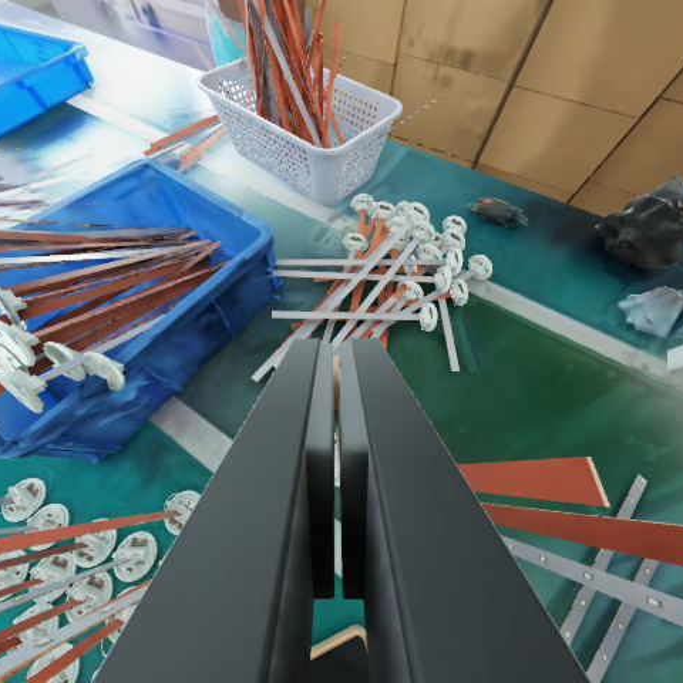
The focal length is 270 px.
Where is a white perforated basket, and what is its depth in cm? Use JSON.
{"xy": [283, 120], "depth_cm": 49.8}
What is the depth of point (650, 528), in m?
0.083
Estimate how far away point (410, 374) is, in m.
0.383
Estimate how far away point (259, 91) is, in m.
0.513
